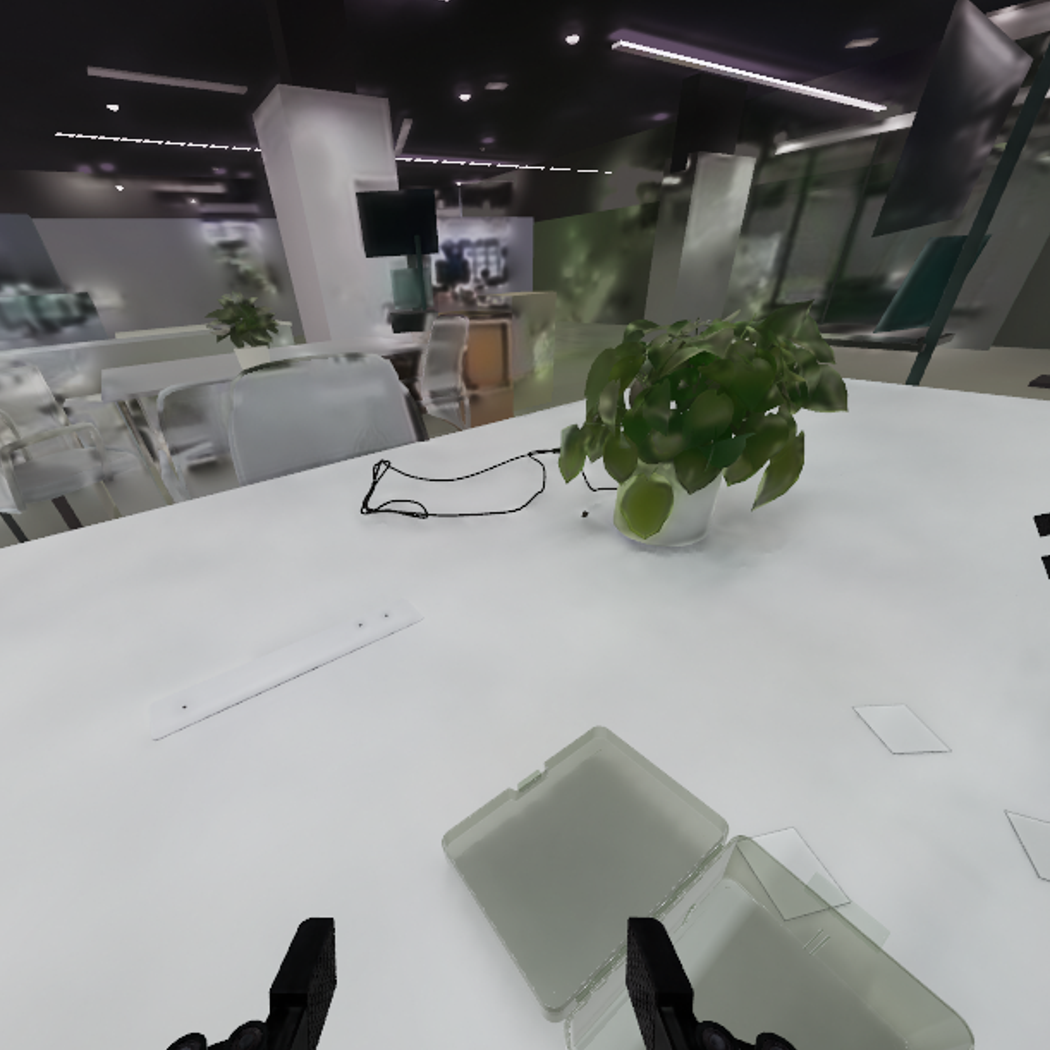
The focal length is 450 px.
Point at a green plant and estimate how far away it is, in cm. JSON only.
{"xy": [684, 461], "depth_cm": 56.1}
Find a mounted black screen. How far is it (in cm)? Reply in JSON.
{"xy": [897, 189], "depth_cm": 123.1}
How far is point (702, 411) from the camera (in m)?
0.51
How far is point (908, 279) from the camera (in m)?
1.27
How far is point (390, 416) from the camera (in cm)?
111.9
